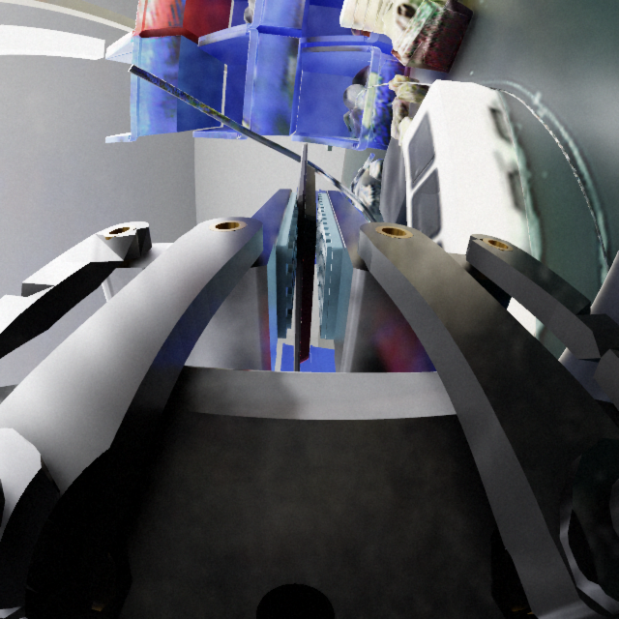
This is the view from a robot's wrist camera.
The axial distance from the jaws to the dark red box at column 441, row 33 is 15 centimetres.
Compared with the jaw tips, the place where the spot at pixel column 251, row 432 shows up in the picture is lower.
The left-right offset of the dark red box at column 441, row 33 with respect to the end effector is 11 centimetres to the right.
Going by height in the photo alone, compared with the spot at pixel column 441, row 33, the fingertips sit lower.
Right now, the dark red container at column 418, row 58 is 23 centimetres from the gripper tips.
